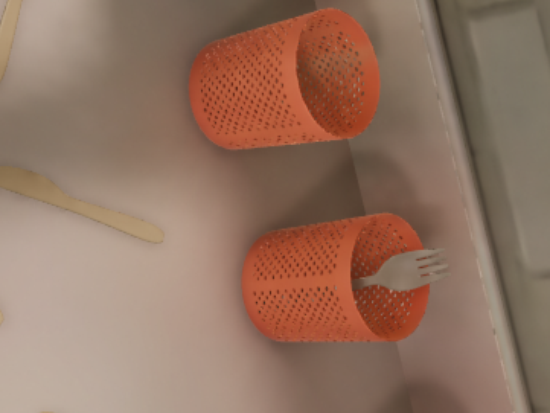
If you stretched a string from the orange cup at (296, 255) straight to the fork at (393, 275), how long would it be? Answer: 3.0 in
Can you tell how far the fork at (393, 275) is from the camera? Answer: 45.1 in
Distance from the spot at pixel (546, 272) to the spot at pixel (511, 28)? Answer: 7.5 in
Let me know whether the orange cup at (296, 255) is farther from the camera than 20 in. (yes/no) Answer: Yes
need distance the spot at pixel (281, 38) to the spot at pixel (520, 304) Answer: 12.1 in
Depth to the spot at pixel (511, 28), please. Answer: 45.9 in
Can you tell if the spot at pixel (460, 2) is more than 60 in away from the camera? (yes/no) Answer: No
